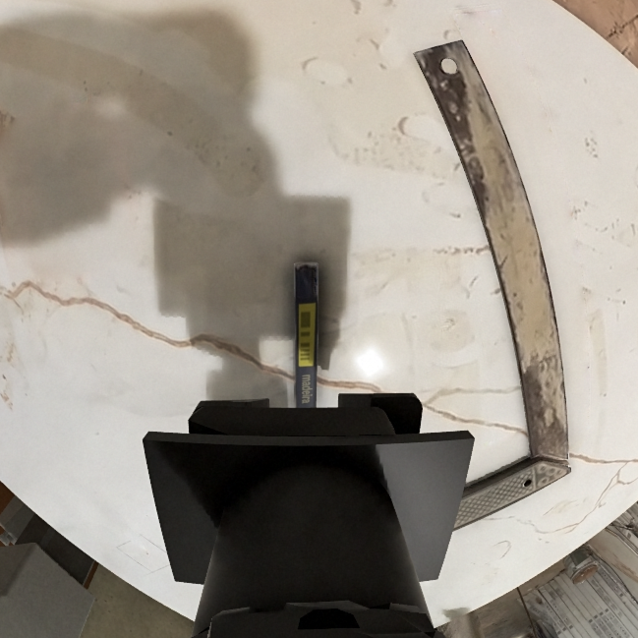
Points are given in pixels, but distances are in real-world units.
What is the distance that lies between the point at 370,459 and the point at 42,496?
0.344 metres

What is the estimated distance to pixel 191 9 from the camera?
0.536ft

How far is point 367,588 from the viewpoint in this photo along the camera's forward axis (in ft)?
0.199

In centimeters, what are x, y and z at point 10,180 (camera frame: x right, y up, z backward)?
(-20.1, 9.5, -18.5)

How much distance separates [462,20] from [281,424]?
241mm

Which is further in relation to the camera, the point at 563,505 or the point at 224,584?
the point at 563,505

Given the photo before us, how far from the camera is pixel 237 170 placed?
0.198m

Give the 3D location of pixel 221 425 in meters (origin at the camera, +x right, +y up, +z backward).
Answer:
(-0.033, -0.036, -0.124)

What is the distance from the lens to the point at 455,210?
210 millimetres

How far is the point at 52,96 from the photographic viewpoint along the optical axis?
172 mm

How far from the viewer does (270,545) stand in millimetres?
72

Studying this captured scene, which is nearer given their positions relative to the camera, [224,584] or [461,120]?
[224,584]

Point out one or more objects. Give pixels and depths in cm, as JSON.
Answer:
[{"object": "metal try square", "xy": [539, 390], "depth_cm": 24.9}]

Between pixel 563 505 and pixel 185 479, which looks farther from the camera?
pixel 563 505

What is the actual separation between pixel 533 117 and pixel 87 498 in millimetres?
448

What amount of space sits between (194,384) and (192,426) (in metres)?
0.121

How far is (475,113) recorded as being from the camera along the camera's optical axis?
0.624ft

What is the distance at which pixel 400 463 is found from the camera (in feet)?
0.358
